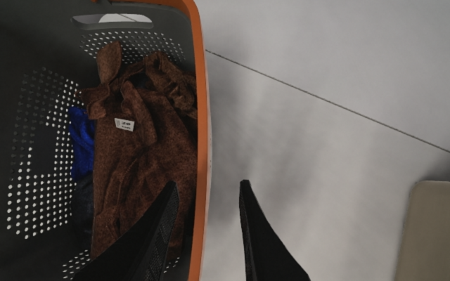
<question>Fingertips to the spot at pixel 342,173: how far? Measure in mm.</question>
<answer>342 mm</answer>
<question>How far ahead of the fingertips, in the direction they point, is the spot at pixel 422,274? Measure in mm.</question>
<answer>31 mm</answer>
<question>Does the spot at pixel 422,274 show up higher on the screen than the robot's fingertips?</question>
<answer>no</answer>
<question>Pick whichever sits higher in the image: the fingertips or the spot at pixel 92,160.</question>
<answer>the spot at pixel 92,160</answer>
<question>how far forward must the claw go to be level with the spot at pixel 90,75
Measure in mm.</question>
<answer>276 mm</answer>
